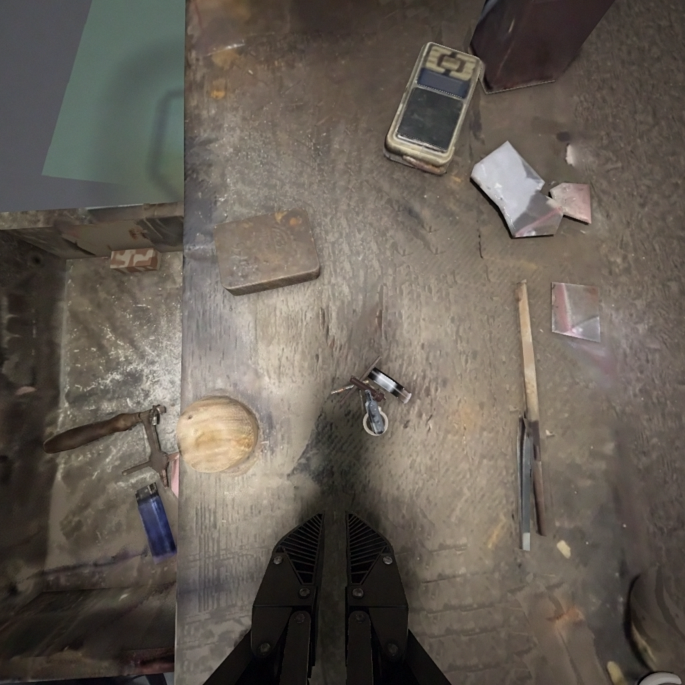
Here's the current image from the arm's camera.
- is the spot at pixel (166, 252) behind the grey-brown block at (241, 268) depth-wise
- Yes.
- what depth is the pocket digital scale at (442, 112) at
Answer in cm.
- 23.9 centimetres.
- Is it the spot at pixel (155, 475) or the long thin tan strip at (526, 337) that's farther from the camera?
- The spot at pixel (155, 475).
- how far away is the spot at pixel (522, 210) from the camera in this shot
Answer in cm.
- 23.6 centimetres.
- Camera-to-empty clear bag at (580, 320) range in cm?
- 23.4 centimetres.
